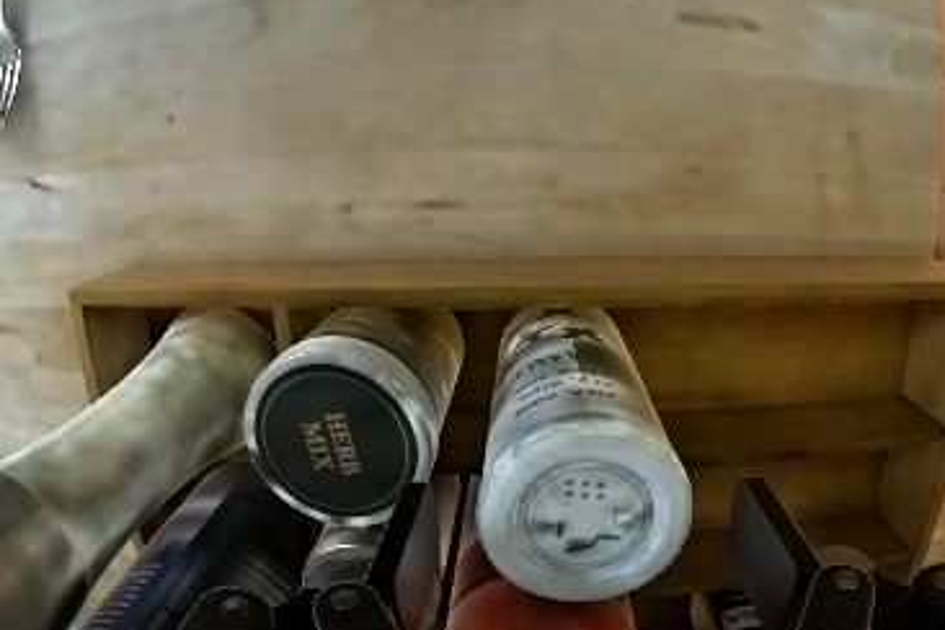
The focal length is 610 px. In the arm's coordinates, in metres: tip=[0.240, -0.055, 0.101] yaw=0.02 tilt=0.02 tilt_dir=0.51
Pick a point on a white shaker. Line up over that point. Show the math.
White shaker: at (538, 344)
Where the gripper would land: (563, 360)
Gap right in the picture ≈ -0.012 m
Gap up in the picture ≈ 0.024 m
Picture right, in the arm's axes = (cos(yaw), sin(yaw)) = (cos(0.02), sin(0.02)) = (1.000, 0.020)
Picture up, in the arm's axes = (-sin(yaw), cos(yaw)) = (-0.020, 1.000)
Move = gap right × picture right + gap up × picture up = -0.012 × (1.000, 0.020) + 0.024 × (-0.020, 1.000) = (-0.012, 0.024) m
New position = tip + move = (0.240, -0.055) + (-0.012, 0.024) = (0.228, -0.031) m
Distance to move = √((-0.012)² + 0.024²) = 0.027 m
Lined up already (within 0.02 m)? 0.027 ≥ 0.02, so no
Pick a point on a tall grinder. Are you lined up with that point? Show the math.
Tall grinder: at (140, 455)
Where the gripper would land: (563, 360)
Gap right in the picture ≈ -0.130 m
Gap up in the picture ≈ 0.000 m
Picture right, in the arm's axes = (cos(yaw), sin(yaw)) = (cos(0.02), sin(0.02)) = (1.000, 0.020)
Picture up, in the arm's axes = (-sin(yaw), cos(yaw)) = (-0.020, 1.000)
Move = gap right × picture right + gap up × picture up = -0.130 × (1.000, 0.020) + 0.000 × (-0.020, 1.000) = (-0.130, -0.003) m
New position = tip + move = (0.240, -0.055) + (-0.130, -0.003) = (0.110, -0.058) m
Distance to move = √((-0.130)² + (-0.003)²) = 0.130 m
Lined up (within 0.02 m)? 0.130 ≥ 0.02, so no
